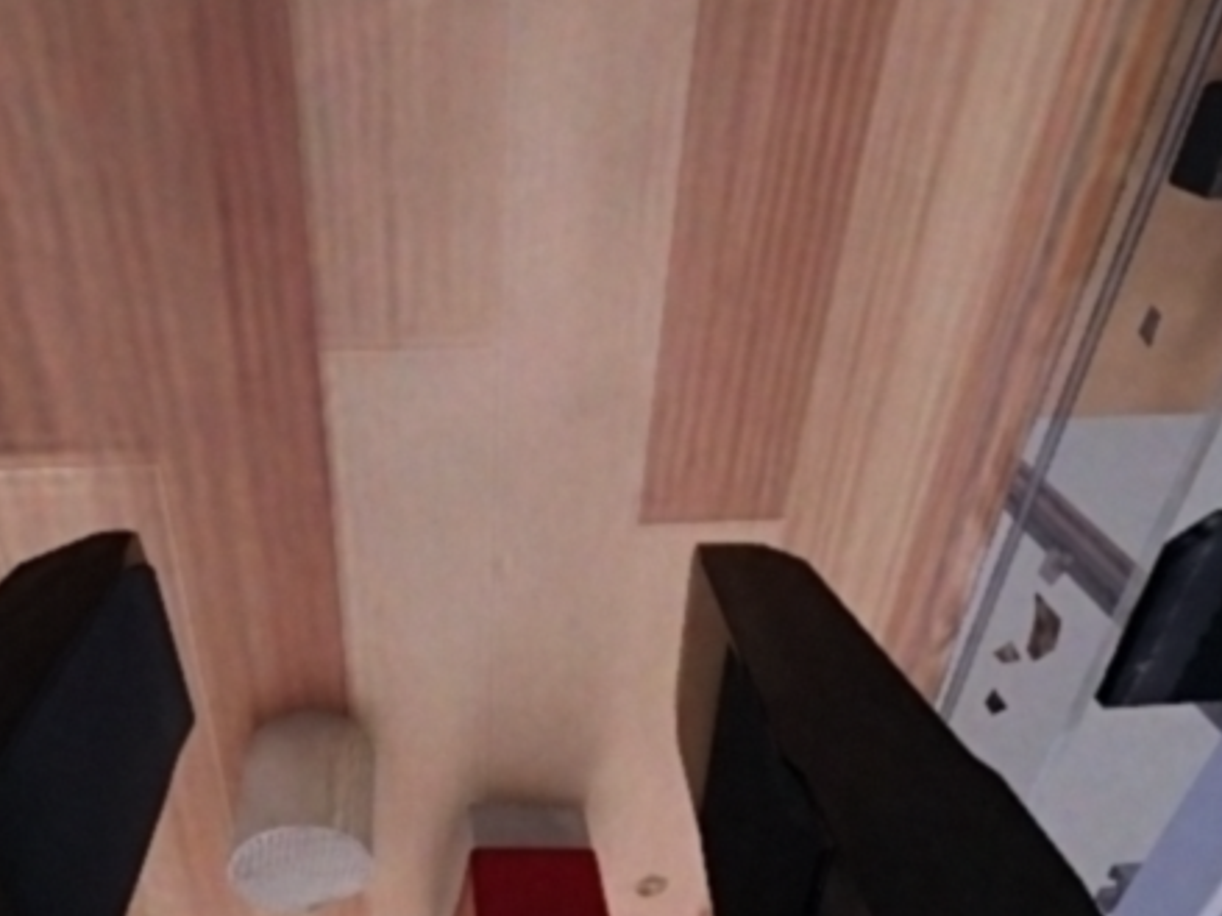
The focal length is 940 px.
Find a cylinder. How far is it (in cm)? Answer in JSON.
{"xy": [315, 817], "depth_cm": 18.1}
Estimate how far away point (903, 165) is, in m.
0.155
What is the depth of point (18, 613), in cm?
7.7
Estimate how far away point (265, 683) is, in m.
0.198
